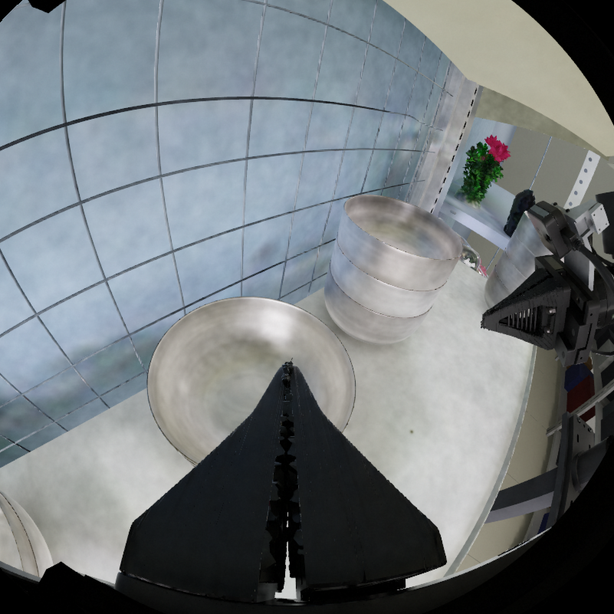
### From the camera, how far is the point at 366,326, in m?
About 0.284 m

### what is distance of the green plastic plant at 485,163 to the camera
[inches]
About 19.3 in

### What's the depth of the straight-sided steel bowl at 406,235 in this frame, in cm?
About 32.3 cm

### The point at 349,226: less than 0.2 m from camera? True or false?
False

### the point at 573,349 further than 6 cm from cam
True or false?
True

